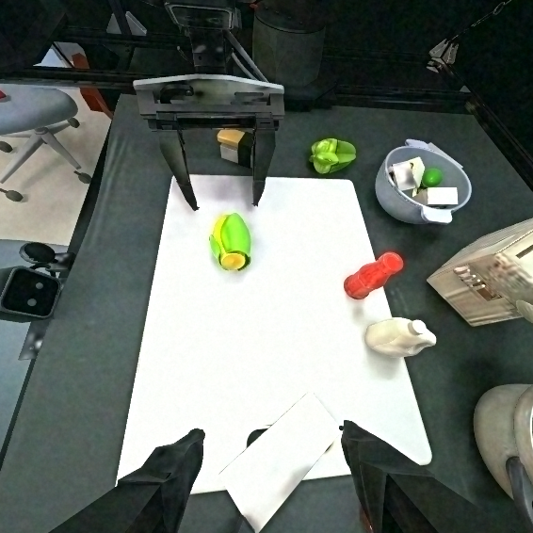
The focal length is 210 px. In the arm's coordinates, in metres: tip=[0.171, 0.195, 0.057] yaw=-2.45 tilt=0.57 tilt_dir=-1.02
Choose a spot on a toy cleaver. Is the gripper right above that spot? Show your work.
Toy cleaver: at (280, 444)
Going straight down, the gripper lands at: (258, 393)
Error right in the picture ≈ 0.020 m
Error up in the picture ≈ -0.040 m
Picture right, in the arm's axes = (cos(yaw), sin(yaw)) = (cos(-2.45), sin(-2.45)) = (-0.770, -0.638)
Picture up, in the arm's axes = (-sin(yaw), cos(yaw)) = (0.638, -0.770)
Move = error right × picture right + error up × picture up = 0.020 × (-0.770, -0.638) + (-0.040) × (0.638, -0.770) = (-0.041, 0.018) m
New position = tip + move = (0.171, 0.195) + (-0.041, 0.018) = (0.130, 0.213) m
Length of the move = √((-0.041)² + 0.018²) = 0.045 m
Lined up (within 0.02 m)? 0.045 ≥ 0.02, so no
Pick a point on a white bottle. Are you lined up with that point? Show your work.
White bottle: at (406, 333)
Going straight down, the gripper lands at: (258, 393)
Error right in the picture ≈ 0.124 m
Error up in the picture ≈ 0.049 m
Picture right, in the arm's axes = (cos(yaw), sin(yaw)) = (cos(-2.45), sin(-2.45)) = (-0.770, -0.638)
Picture up, in the arm's axes = (-sin(yaw), cos(yaw)) = (0.638, -0.770)
Move = error right × picture right + error up × picture up = 0.124 × (-0.770, -0.638) + 0.049 × (0.638, -0.770) = (-0.064, -0.117) m
New position = tip + move = (0.171, 0.195) + (-0.064, -0.117) = (0.107, 0.078) m
Length of the move = √((-0.064)² + (-0.117)²) = 0.133 m
Lined up (within 0.02 m)? 0.133 ≥ 0.02, so no
